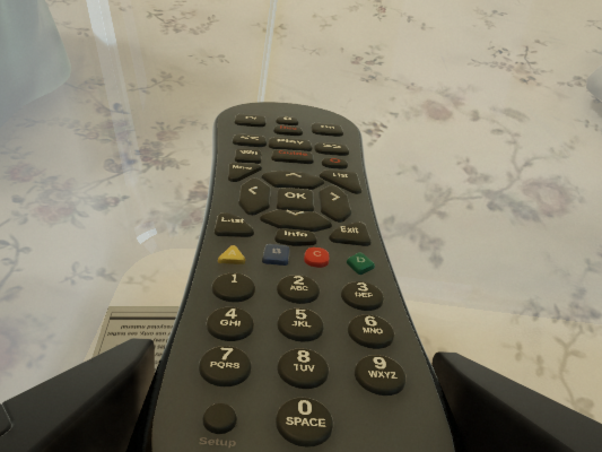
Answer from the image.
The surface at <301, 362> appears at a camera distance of 9.3 cm.
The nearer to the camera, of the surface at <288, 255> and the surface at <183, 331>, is the surface at <183, 331>.
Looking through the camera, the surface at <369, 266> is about 12.1 cm away.
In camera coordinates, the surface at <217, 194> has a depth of 14.4 cm.
